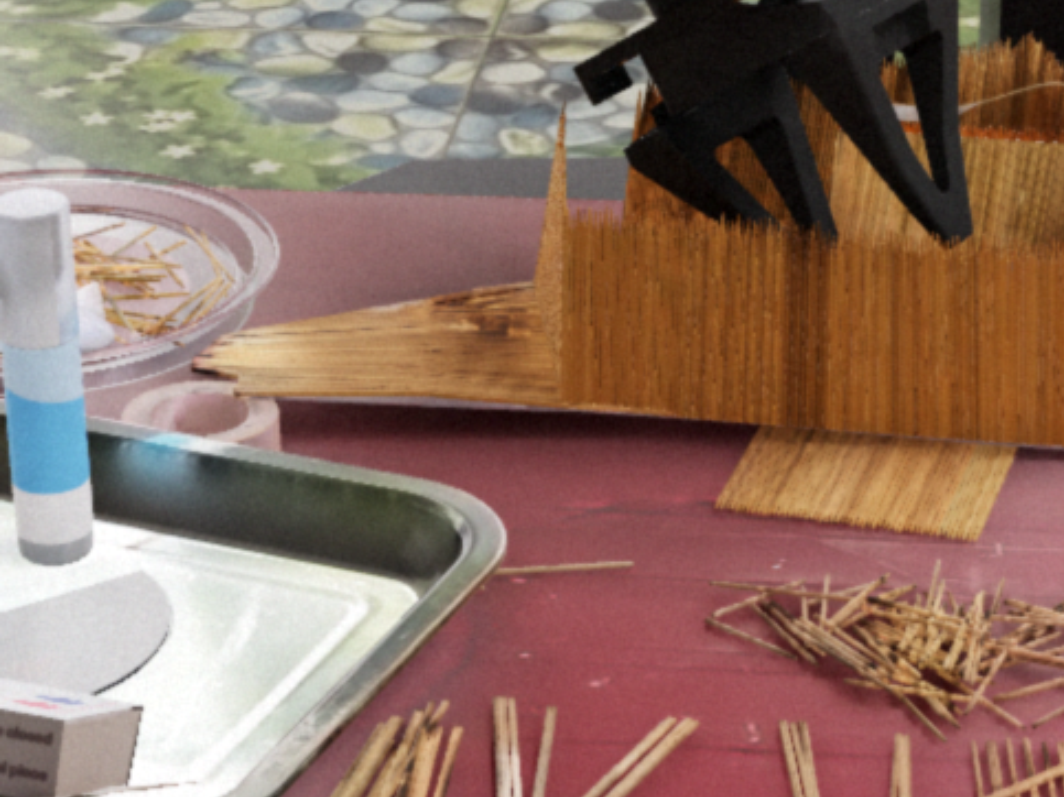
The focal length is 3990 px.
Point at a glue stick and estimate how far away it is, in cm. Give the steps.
Location: (47, 404)
Edges: (9, 454), (87, 447)
Span in pixels = √((87 − 9)² + (454 − 447)²) = 78 px
True span ≈ 2.2 cm
Depth = focal length × true span / span in pixels = 3990 × 2.2 / 78 = 112.5 cm
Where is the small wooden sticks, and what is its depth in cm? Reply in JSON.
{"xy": [362, 778], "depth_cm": 101.7}
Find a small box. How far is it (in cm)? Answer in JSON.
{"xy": [42, 727], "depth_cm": 97.4}
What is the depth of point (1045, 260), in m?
1.163
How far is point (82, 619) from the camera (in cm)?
109.2
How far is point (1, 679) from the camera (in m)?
1.021
